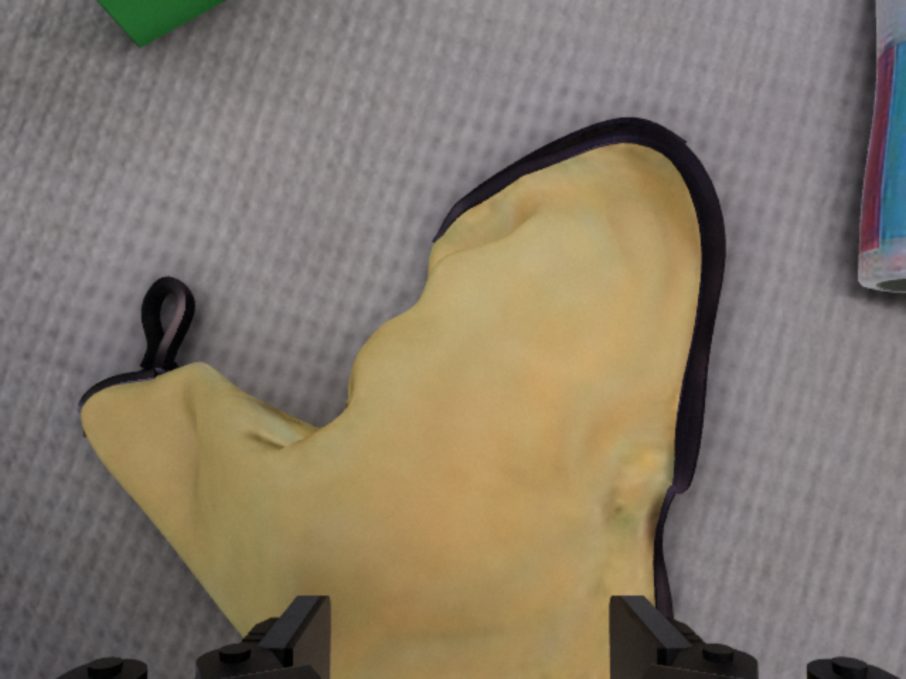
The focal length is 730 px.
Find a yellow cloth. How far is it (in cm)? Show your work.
Position in the image: (541, 425)
Endpoints: (177, 552), (709, 362)
Apparent span = √((709 - 177)² + (552 - 362)²) = 565 px
True span ≈ 22.6 cm
Depth = focal length × true span / apparent span = 730 × 22.6 / 565 = 29.2 cm
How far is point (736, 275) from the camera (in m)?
0.32
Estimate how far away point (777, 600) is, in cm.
31.2
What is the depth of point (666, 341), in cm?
31.5
